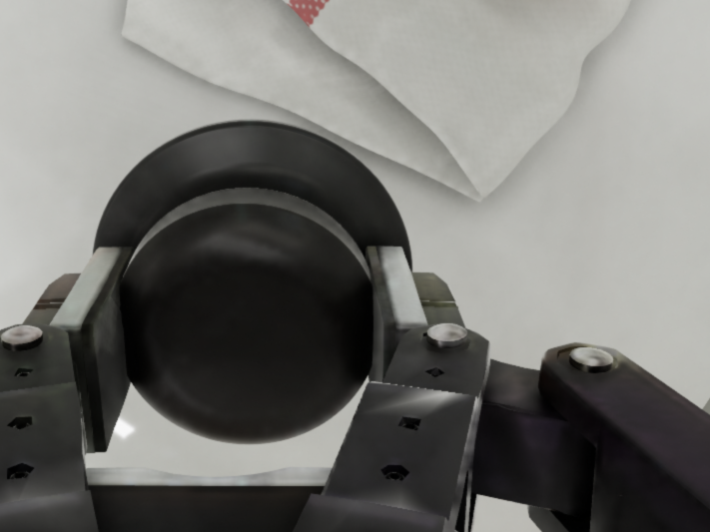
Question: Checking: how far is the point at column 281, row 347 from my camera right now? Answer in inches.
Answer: about 5.7 in

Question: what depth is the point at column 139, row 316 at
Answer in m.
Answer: about 0.144 m

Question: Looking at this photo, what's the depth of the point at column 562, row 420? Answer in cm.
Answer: about 11.6 cm

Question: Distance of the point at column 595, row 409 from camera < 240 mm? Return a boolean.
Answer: true

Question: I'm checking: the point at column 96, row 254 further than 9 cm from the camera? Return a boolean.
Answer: true

